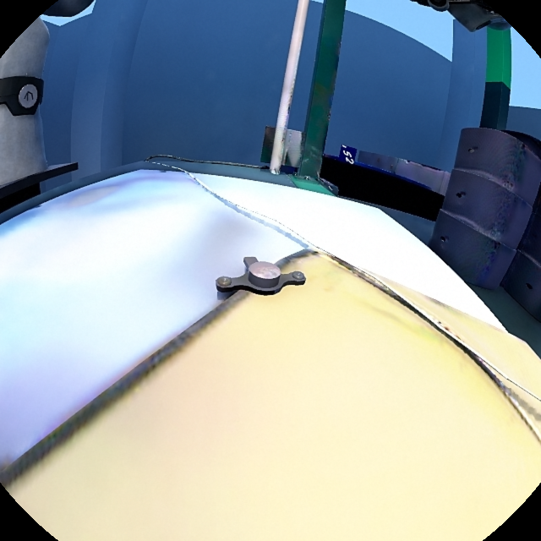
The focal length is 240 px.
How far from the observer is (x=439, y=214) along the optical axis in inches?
7.15

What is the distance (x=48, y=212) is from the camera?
0.400 feet

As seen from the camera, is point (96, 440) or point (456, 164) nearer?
point (96, 440)

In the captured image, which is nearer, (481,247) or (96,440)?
(96,440)

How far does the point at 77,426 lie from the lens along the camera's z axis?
0.092 feet

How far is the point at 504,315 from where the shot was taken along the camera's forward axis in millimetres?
115

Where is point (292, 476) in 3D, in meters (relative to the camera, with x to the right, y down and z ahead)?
(0.004, 0.036, 0.031)

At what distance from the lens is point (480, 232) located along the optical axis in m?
0.133

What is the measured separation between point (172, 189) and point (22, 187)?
0.219 m

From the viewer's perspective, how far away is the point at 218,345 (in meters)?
0.056

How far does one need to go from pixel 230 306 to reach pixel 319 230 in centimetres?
10.4

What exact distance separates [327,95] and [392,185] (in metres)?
0.251

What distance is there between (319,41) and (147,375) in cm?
49.0

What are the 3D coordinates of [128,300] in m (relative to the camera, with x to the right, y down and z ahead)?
(-0.047, 0.010, 0.068)

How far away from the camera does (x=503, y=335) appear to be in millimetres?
73

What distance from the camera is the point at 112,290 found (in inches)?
2.75

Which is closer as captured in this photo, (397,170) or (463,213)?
(463,213)
